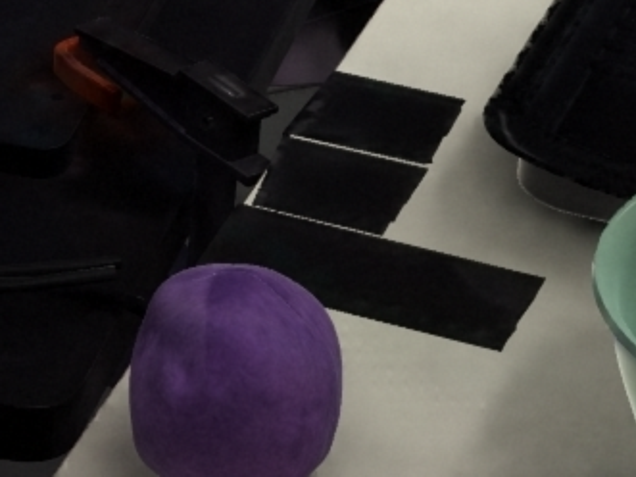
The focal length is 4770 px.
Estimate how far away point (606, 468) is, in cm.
148.7
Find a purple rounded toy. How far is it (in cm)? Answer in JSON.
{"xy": [204, 352], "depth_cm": 140.9}
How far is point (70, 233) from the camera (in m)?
1.659
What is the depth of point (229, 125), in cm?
166.8
